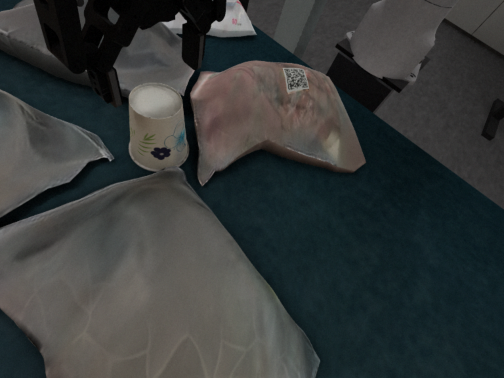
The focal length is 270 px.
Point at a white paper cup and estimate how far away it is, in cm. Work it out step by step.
Position in the image: (149, 149)
Endpoints: (158, 83), (158, 170)
Span in the image = 170 − 83 = 87 px
Real span ≈ 9.8 cm
Depth = focal length × real span / span in the image = 270 × 9.8 / 87 = 30.4 cm
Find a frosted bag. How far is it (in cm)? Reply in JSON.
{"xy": [283, 123], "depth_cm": 37.6}
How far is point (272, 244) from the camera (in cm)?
31.4
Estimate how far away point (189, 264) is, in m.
0.23
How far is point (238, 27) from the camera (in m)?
0.49
